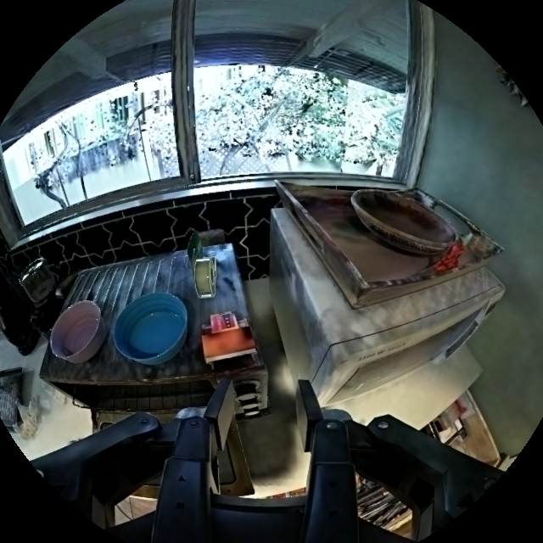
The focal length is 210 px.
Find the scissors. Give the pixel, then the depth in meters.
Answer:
(434, 267), 0.287 meters

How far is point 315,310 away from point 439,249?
0.247 metres

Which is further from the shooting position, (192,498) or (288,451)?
(288,451)

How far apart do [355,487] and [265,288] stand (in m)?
0.691

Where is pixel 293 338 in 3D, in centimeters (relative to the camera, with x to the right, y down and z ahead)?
(4.4, 13.1, 40.1)

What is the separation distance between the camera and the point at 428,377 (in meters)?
0.441

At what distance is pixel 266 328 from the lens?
59.4cm

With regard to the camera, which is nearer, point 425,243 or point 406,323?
point 406,323

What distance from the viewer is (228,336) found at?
0.698ft

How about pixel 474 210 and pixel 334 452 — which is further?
pixel 474 210

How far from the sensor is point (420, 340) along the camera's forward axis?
249mm

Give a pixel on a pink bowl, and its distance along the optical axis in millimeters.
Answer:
(72, 325), 253 millimeters

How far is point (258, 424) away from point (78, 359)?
0.380 metres

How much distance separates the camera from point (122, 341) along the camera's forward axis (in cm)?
23.9

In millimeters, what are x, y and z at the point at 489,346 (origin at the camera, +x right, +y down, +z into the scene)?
(715, 246, 396)

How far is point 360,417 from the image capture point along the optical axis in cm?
38.7

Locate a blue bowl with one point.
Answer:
(153, 319)

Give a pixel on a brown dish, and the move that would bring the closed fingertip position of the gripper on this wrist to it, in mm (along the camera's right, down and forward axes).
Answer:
(384, 221), offset (265, -184, 328)

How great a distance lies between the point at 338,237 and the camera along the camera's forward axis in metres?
0.392

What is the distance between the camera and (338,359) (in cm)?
21.4

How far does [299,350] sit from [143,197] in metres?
0.574
